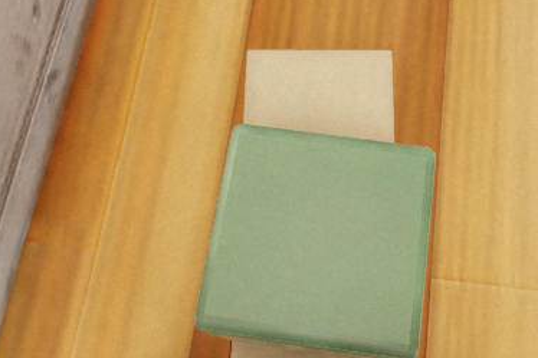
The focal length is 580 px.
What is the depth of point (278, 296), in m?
0.074
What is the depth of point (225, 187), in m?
0.078
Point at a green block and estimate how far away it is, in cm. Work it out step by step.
Pixel: (324, 272)
Edge pixels: (304, 352), (332, 135)
Size in pixels = √((332 - 304)² + (352 - 135)²) = 219 px
Physical size ≈ 2.9 cm
Depth = focal length × physical size / size in pixels = 580 × 2.9 / 219 = 7.7 cm
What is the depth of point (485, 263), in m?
0.149
